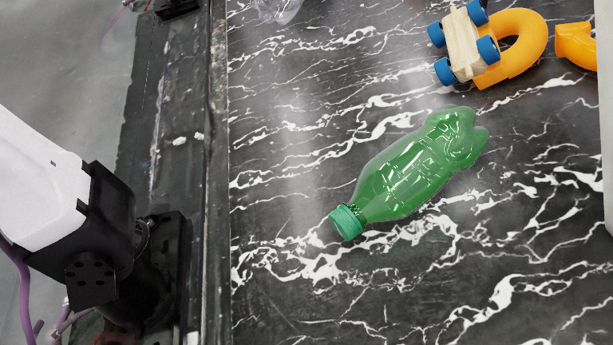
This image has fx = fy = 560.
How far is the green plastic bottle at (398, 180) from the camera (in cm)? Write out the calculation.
Physical size ≈ 14.0 cm
Endpoints: (352, 218), (474, 120)
Size in the image = √((474 − 352)² + (218 − 120)²) = 156 px
Distance from the camera = focal length × physical size / size in the image = 560 × 14.0 / 156 = 50.3 cm
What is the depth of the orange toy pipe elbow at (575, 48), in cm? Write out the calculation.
Physical size ≈ 4.3 cm
Endpoints: (575, 22), (575, 63)
Size in the image = 63 − 22 = 41 px
Distance from the camera = focal length × physical size / size in the image = 560 × 4.3 / 41 = 58.7 cm
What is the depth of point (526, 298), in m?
0.439
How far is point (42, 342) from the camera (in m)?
0.560
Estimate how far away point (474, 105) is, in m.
0.581
